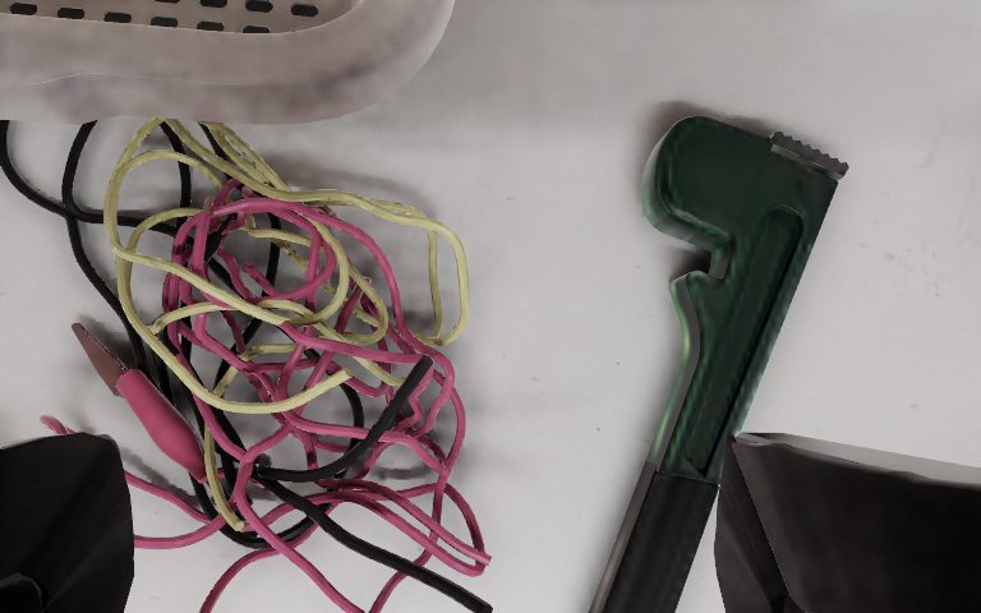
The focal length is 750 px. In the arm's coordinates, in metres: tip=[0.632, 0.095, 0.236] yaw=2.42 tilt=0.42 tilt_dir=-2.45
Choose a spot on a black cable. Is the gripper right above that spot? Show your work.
Black cable: at (314, 516)
Going straight down, the gripper lands at: (435, 425)
Error right in the image: about -0.032 m
Error up in the image: about -0.023 m
Image right, in the arm's axes = (cos(yaw), sin(yaw)) = (cos(2.42), sin(2.42)) = (-0.751, 0.661)
Image up, in the arm's axes = (-sin(yaw), cos(yaw)) = (-0.661, -0.751)
Move = error right * image right + error up * image up = -0.032 * (-0.751, 0.661) + (-0.023) * (-0.661, -0.751) = (0.039, -0.004) m
Target = tip + move = (0.632, 0.095) + (0.039, -0.004) = (0.671, 0.091) m
Distance to move = sqrt(0.039^2 + (-0.004)^2) = 0.039 m
Lined up (within 0.02 m)? 0.039 >= 0.02, so no
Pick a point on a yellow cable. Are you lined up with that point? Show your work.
Yellow cable: at (321, 194)
Going straight down, the gripper lands at: (435, 425)
Error right in the image: about -0.030 m
Error up in the image: about 0.063 m
Image right, in the arm's axes = (cos(yaw), sin(yaw)) = (cos(2.42), sin(2.42)) = (-0.751, 0.661)
Image up, in the arm's axes = (-sin(yaw), cos(yaw)) = (-0.661, -0.751)
Move = error right * image right + error up * image up = -0.030 * (-0.751, 0.661) + 0.063 * (-0.661, -0.751) = (-0.019, -0.067) m
Target = tip + move = (0.632, 0.095) + (-0.019, -0.067) = (0.613, 0.028) m
Distance to move = sqrt((-0.019)^2 + (-0.067)^2) = 0.070 m
Lined up (within 0.02 m)? 0.070 >= 0.02, so no
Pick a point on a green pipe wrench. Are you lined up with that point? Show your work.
Green pipe wrench: at (727, 216)
Going straight down, the gripper lands at: (435, 425)
Error right in the image: about 0.097 m
Error up in the image: about 0.069 m
Image right, in the arm's axes = (cos(yaw), sin(yaw)) = (cos(2.42), sin(2.42)) = (-0.751, 0.661)
Image up, in the arm's axes = (-sin(yaw), cos(yaw)) = (-0.661, -0.751)
Move = error right * image right + error up * image up = 0.097 * (-0.751, 0.661) + 0.069 * (-0.661, -0.751) = (-0.118, 0.012) m
Target = tip + move = (0.632, 0.095) + (-0.118, 0.012) = (0.514, 0.107) m
Distance to move = sqrt((-0.118)^2 + 0.012^2) = 0.119 m
Lined up (within 0.02 m)? 0.119 >= 0.02, so no
